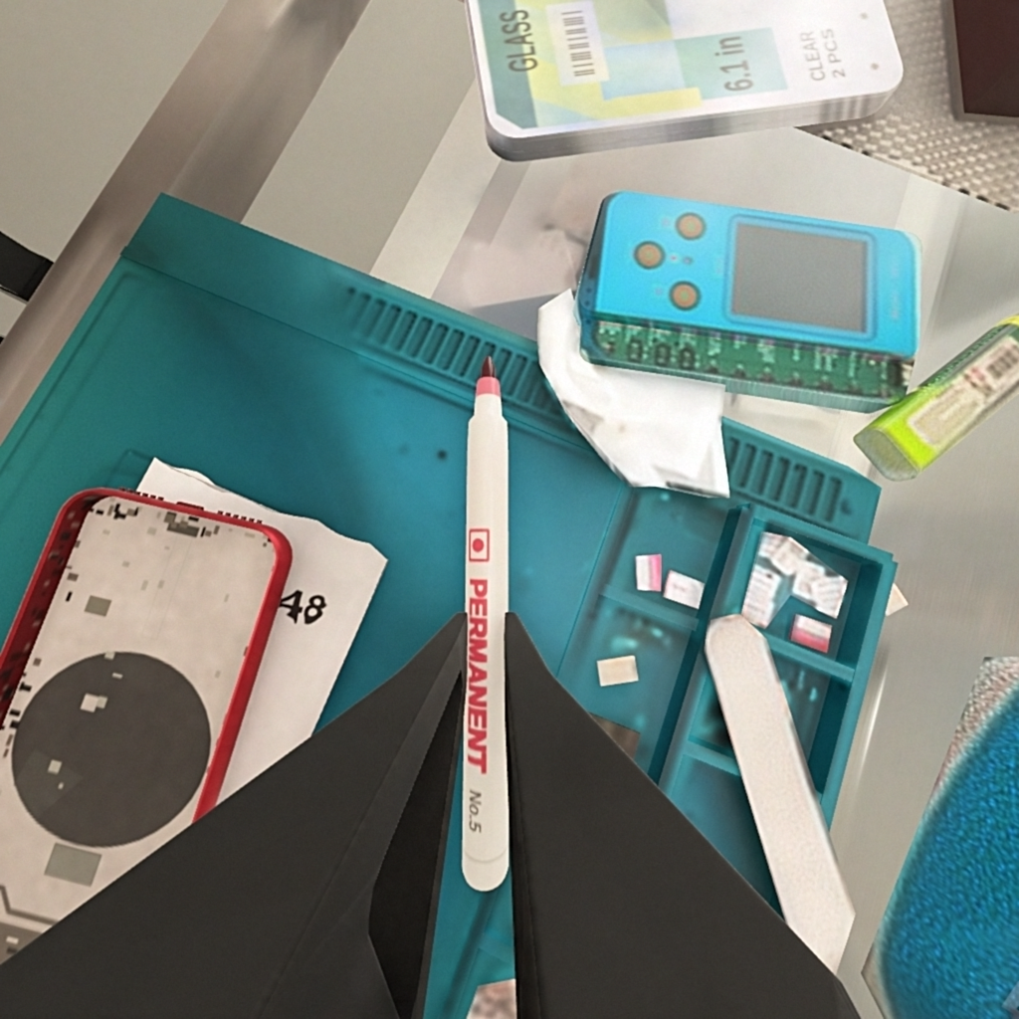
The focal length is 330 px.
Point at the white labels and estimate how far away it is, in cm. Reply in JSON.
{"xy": [767, 586], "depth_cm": 11.3}
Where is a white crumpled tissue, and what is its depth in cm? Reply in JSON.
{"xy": [642, 431], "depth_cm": 11.1}
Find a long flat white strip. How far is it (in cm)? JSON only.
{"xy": [729, 655], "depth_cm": 10.3}
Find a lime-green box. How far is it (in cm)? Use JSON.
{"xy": [995, 355], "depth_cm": 11.9}
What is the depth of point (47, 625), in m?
0.104
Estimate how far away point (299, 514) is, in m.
0.117
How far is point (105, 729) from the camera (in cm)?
10.1
